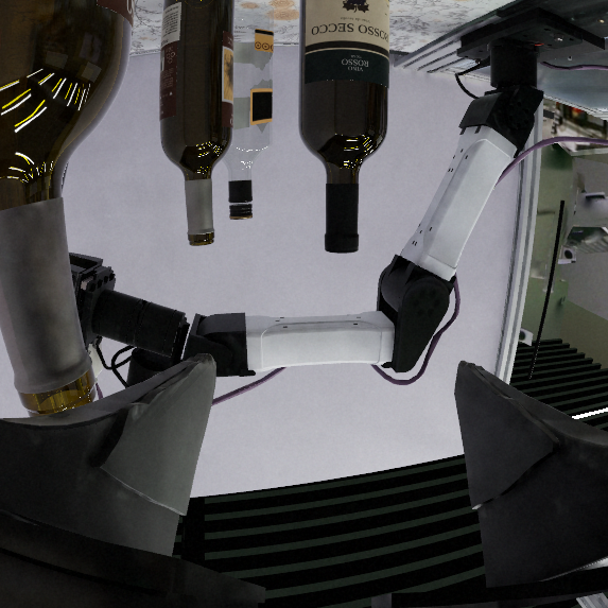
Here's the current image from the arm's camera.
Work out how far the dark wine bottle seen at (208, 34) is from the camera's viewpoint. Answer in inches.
Roughly 13.3 in from the viewpoint.
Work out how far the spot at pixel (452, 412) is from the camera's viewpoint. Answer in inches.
Roughly 38.6 in from the viewpoint.
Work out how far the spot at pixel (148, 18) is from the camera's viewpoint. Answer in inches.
Roughly 16.5 in from the viewpoint.
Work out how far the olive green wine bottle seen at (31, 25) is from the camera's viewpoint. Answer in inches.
Roughly 2.7 in from the viewpoint.
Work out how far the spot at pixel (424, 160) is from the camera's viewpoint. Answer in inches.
Roughly 30.7 in from the viewpoint.
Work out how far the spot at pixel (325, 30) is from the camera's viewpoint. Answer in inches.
Roughly 10.8 in from the viewpoint.
